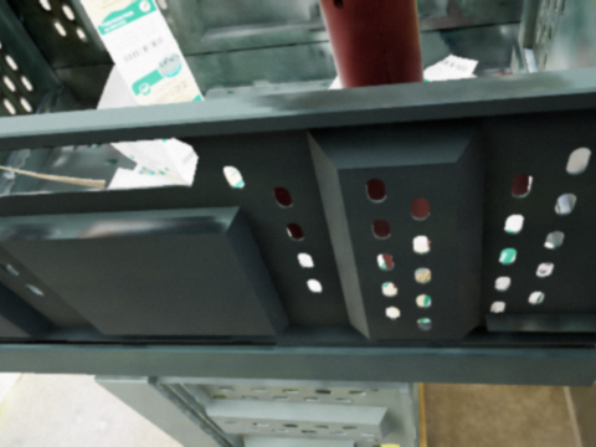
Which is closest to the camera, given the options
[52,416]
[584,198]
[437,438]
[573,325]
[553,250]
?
[584,198]

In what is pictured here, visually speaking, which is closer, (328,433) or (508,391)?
(328,433)

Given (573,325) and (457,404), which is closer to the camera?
(573,325)

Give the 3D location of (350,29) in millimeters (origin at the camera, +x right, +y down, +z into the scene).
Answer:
(25, -92, 258)

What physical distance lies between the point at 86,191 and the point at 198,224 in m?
0.06

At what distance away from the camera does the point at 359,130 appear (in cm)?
23.5

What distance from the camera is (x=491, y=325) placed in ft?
1.17

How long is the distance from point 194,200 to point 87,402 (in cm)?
105.8

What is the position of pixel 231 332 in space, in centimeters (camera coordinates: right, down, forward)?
(-4.8, 7.9, 39.6)

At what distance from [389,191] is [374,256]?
56mm

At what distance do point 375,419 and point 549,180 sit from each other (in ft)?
1.18

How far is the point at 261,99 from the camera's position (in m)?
0.23

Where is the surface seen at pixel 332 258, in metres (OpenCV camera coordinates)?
(0.021, 0.021, 0.325)

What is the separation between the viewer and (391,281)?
0.32 metres

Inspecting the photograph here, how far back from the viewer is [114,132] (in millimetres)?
238

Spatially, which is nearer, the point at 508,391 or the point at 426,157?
the point at 426,157

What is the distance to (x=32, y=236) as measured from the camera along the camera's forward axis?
318 mm

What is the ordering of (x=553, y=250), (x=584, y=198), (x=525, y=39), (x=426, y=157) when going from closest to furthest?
(x=426, y=157) → (x=584, y=198) → (x=553, y=250) → (x=525, y=39)

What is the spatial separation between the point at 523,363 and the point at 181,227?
257 mm

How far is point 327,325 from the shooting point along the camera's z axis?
40.1 cm

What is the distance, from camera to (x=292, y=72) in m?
0.67

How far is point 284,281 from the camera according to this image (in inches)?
13.90

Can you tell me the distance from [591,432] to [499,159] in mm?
788
